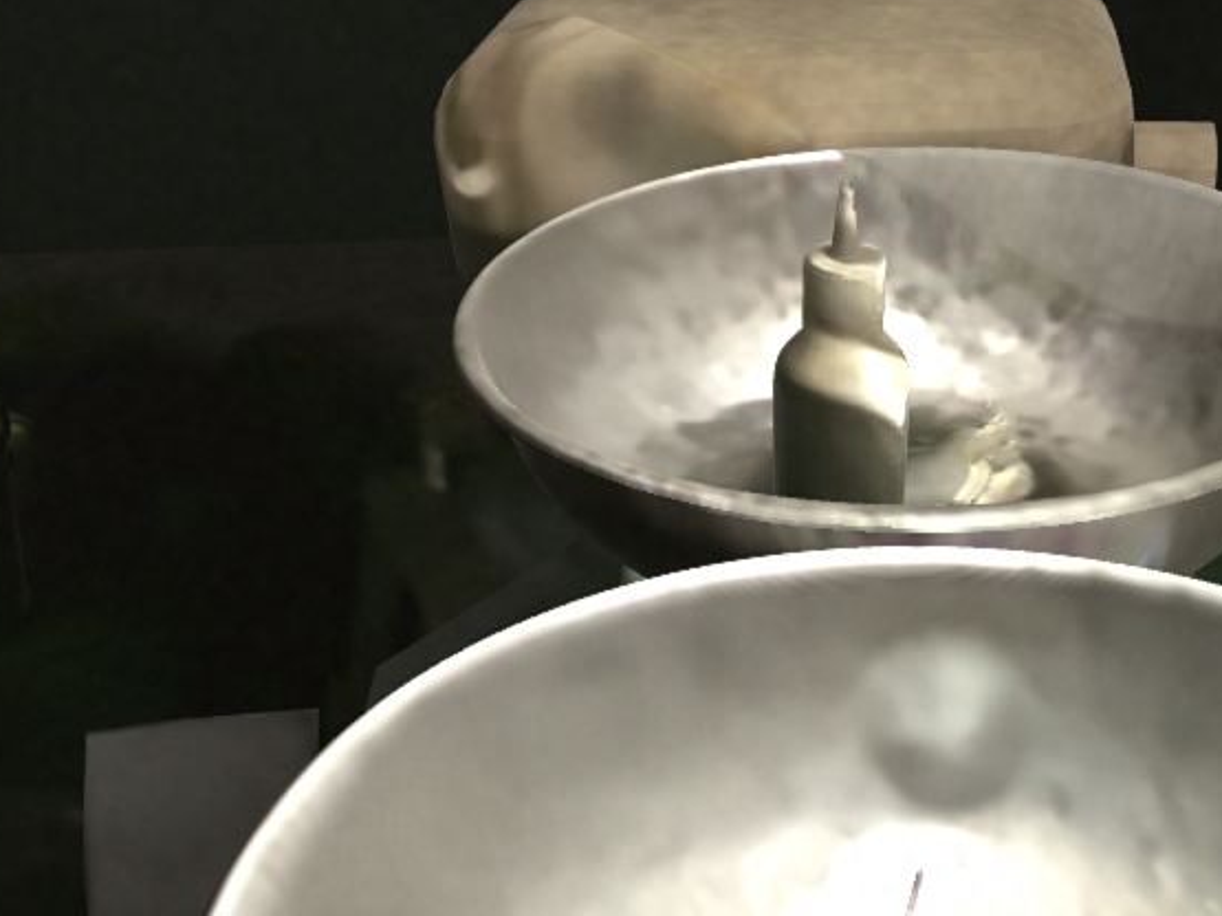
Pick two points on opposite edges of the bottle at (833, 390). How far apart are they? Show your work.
Real span ≈ 4.5 cm
Edge pixels: (772, 390), (908, 390)
Span in the image = 908 - 772 = 136 px
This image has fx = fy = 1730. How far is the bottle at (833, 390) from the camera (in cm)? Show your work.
Depth = focal length * real span / span in the image = 1730 * 4.5 / 136 = 57.2 cm
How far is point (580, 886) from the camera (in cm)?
44.4
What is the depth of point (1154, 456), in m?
0.66
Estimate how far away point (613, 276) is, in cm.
72.2
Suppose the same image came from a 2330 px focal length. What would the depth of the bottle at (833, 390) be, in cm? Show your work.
Depth = focal length * real span / span in the image = 2330 * 4.5 / 136 = 77.1 cm
